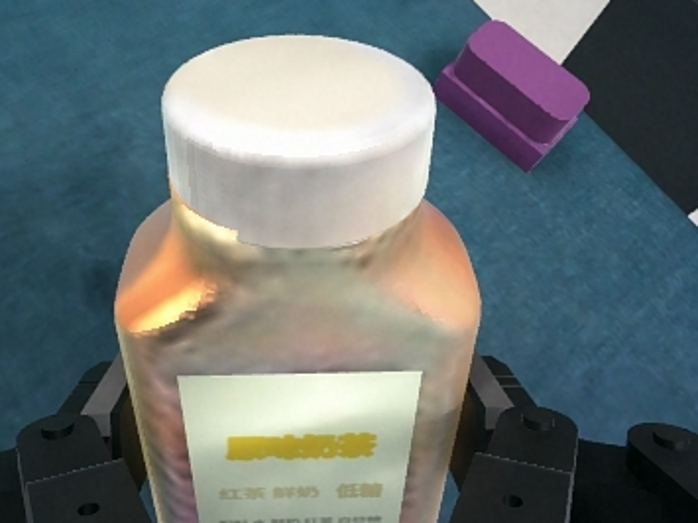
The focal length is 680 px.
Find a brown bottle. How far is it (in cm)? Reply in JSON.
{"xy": [321, 417], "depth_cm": 11.5}
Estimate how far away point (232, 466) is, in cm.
12.2
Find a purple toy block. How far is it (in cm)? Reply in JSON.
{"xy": [512, 107], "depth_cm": 30.8}
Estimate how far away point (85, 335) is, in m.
0.259
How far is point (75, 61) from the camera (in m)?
0.316
